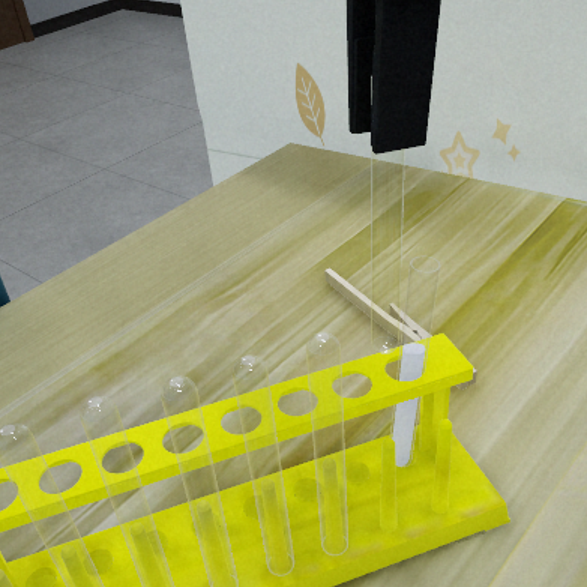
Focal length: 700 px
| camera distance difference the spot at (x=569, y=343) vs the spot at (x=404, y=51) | 25.3 cm |
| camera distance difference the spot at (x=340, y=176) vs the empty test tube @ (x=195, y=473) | 48.6 cm |
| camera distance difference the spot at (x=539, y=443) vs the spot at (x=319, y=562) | 7.6 cm |
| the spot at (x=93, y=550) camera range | 39.4 cm |
